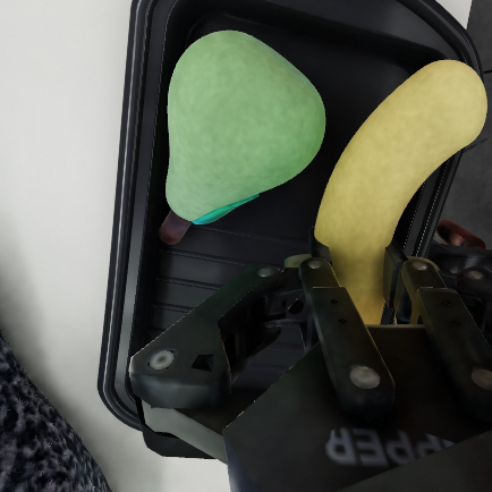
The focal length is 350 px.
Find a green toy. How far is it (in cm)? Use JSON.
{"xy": [248, 118], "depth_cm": 11.1}
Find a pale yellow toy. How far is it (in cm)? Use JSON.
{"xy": [437, 119], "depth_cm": 11.6}
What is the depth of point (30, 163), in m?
0.168
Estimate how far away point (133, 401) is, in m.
0.188
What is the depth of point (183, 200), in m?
0.145
